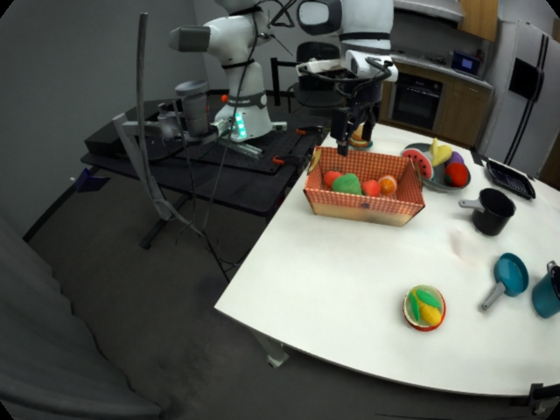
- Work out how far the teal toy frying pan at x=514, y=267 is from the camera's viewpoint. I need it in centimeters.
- roughly 36.8 cm
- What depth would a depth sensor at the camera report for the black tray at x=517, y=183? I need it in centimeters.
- roughly 58.4 cm
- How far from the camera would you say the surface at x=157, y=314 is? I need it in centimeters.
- roughly 113.4 cm
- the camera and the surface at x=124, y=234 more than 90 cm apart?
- yes
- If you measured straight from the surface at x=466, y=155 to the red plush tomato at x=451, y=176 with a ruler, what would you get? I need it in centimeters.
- roughly 34.0 cm
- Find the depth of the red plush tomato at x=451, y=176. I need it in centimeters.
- roughly 54.4 cm
